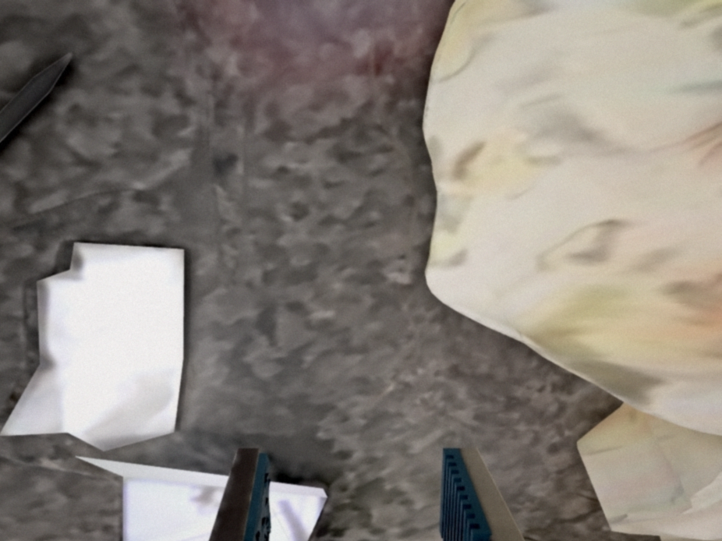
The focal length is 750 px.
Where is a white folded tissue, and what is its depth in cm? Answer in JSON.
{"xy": [107, 305], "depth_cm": 34.0}
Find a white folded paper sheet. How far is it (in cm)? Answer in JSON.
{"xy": [145, 518], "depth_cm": 42.7}
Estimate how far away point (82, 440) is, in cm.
39.4
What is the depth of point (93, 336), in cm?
34.9
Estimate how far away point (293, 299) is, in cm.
34.6
